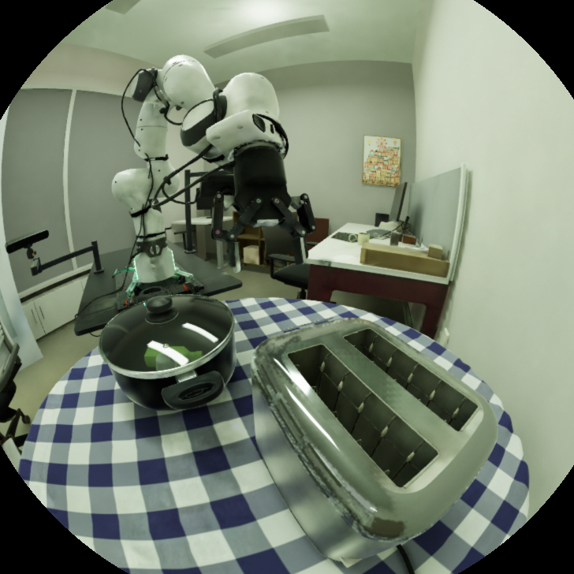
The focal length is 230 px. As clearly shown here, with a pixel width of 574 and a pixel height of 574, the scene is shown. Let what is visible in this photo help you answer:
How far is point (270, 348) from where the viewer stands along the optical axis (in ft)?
0.632

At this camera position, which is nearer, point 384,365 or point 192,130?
point 384,365

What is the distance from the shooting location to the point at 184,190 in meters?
0.255

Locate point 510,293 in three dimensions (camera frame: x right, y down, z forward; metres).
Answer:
(0.630, 0.023, 0.433)

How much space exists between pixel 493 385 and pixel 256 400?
676 mm

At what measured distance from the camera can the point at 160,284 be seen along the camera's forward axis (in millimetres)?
755

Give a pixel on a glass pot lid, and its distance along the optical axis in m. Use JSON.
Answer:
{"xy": [136, 343], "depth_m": 0.275}

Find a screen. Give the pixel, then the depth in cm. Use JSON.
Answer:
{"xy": [403, 192], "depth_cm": 158.5}

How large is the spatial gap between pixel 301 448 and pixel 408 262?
3.552 feet

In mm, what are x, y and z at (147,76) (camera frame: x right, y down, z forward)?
(-374, -545, 342)

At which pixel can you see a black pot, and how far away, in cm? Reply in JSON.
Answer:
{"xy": [156, 393], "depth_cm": 26.2}

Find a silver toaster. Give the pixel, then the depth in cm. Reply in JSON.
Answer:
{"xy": [331, 431], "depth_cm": 11.4}

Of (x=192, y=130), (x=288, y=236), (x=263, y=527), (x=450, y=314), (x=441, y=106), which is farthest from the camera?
(x=288, y=236)

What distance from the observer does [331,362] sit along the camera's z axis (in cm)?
19.1

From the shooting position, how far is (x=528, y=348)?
0.311 meters

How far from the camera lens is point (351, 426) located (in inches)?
6.81

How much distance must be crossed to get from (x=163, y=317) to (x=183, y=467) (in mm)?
225

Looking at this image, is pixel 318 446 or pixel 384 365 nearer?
pixel 318 446

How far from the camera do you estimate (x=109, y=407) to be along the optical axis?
28.0 cm

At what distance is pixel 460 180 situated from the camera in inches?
29.83
